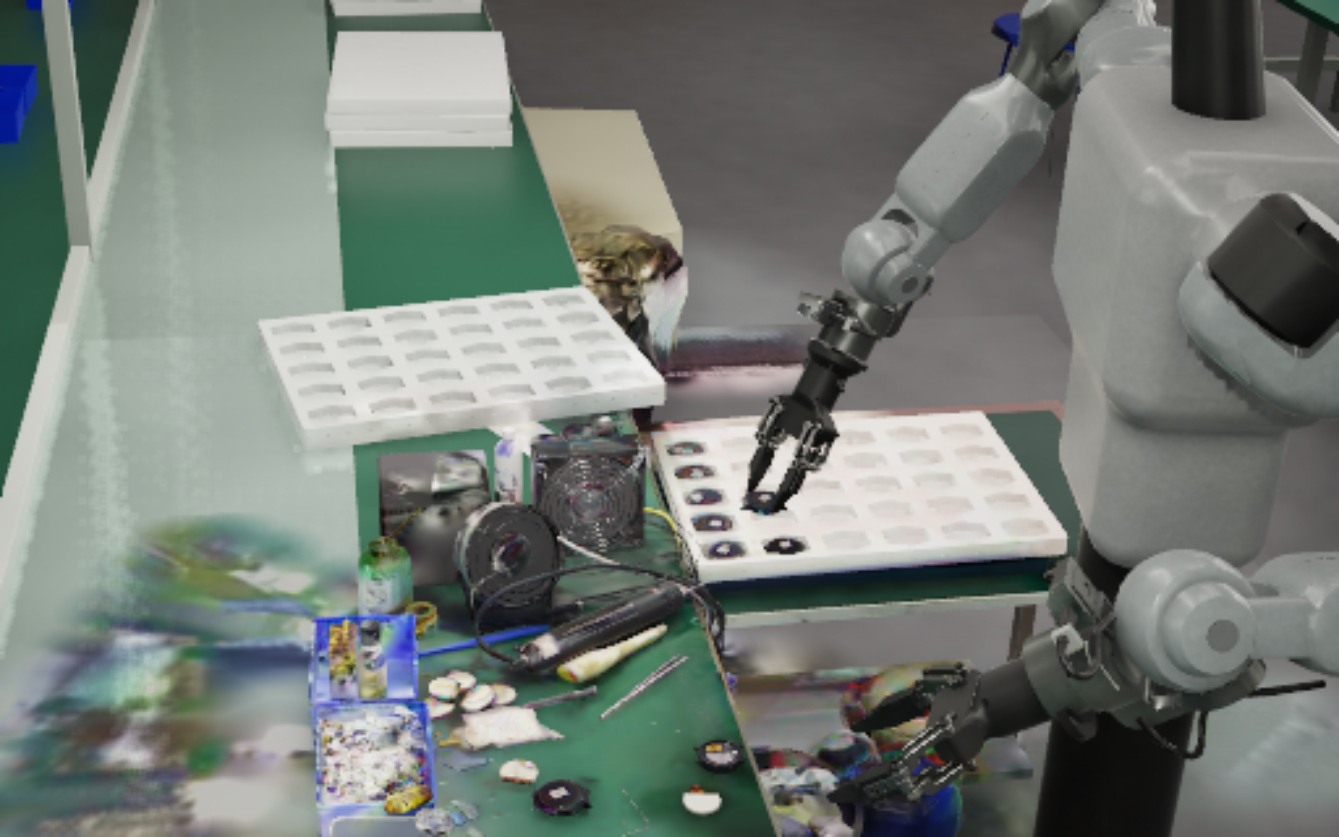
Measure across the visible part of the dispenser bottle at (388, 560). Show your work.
Actual span ≈ 5.4 cm
Edge pixels: (358, 557), (410, 563)
Apparent span = sqrt((410 - 358)^2 + (563 - 557)^2) = 52 px
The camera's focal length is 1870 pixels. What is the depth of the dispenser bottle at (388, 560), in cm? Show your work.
Distance from the camera = focal length * actual span / apparent span = 1870 * 5.4 / 52 = 194.2 cm
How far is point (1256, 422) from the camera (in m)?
1.48
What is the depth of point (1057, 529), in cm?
232.7
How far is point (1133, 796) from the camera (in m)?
1.74
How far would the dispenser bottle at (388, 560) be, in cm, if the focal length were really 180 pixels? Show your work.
Distance from the camera = focal length * actual span / apparent span = 180 * 5.4 / 52 = 18.7 cm
